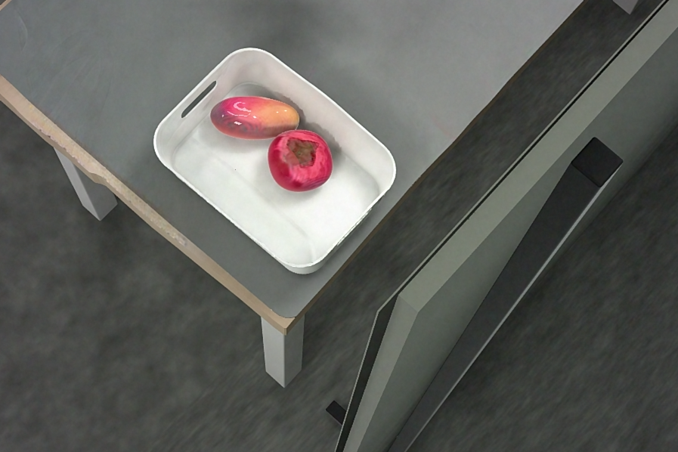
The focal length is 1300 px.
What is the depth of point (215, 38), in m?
1.849
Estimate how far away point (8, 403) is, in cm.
246.3
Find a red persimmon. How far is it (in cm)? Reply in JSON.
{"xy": [296, 172], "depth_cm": 173.8}
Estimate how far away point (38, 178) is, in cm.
258.6
